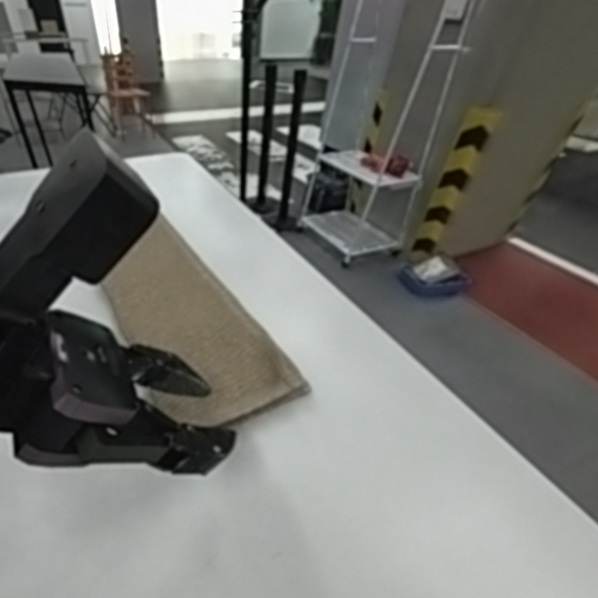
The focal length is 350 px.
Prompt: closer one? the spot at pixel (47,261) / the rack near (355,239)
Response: The spot at pixel (47,261).

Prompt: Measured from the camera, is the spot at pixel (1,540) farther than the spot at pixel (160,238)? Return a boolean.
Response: False

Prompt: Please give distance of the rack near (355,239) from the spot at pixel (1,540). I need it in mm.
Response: 2072mm.

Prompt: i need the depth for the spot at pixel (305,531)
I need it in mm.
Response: 272mm.

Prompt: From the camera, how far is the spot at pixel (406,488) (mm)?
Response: 323mm.

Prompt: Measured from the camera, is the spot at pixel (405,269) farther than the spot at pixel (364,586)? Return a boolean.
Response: True

